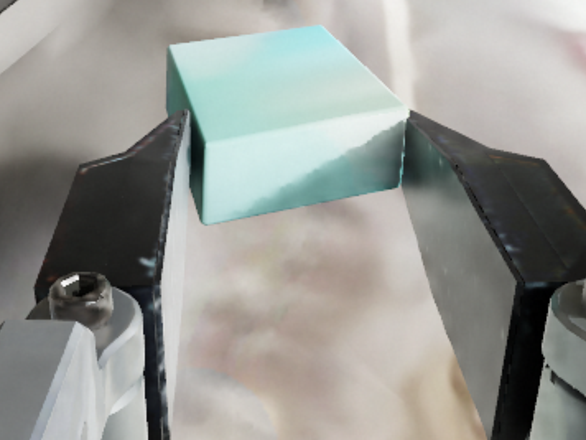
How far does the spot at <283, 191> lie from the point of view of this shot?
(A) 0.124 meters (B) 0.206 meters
(A) 0.124 meters
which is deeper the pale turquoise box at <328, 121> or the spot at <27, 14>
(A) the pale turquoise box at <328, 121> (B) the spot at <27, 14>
(B) the spot at <27, 14>
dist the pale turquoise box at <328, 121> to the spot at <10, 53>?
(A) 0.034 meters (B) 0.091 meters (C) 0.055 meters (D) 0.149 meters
(D) 0.149 meters
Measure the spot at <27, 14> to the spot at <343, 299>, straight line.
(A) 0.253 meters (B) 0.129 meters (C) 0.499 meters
(B) 0.129 meters
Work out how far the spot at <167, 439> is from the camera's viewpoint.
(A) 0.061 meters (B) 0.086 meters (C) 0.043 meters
(B) 0.086 meters
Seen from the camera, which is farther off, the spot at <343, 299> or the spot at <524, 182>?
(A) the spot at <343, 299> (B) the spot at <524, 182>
(A) the spot at <343, 299>
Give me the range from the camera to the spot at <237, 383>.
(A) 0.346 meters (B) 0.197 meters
(B) 0.197 meters
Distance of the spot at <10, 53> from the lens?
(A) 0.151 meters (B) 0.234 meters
(B) 0.234 meters
